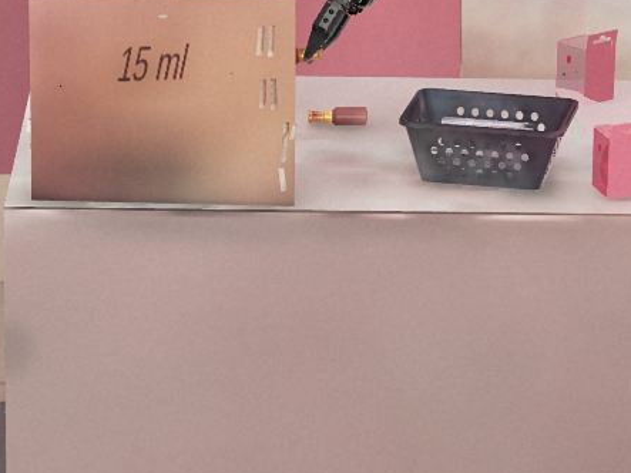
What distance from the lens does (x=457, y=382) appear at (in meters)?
3.635

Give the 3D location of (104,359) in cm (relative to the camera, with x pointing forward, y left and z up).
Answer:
(362.3, 19.8, -11.6)

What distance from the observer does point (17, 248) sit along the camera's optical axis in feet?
11.771

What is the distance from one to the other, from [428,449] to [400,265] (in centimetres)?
18.6

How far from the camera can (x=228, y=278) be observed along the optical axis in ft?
11.810

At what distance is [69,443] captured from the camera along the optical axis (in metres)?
3.649

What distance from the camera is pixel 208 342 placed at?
3.619m

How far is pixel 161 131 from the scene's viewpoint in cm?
357.8

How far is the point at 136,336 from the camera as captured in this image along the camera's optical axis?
361.6 centimetres

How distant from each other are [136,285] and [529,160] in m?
0.389

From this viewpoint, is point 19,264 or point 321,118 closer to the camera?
point 19,264

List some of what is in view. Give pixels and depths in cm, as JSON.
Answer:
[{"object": "black plastic basket", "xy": [426, 118], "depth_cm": 374.4}, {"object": "pink box", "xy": [611, 160], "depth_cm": 362.0}]

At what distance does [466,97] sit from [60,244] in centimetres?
43.9

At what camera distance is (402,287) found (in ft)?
11.825

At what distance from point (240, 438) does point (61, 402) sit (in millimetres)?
172

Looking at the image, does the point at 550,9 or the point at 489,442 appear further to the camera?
the point at 550,9

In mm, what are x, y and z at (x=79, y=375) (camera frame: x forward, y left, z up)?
(3628, 222, -131)

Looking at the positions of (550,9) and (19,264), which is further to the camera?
(550,9)
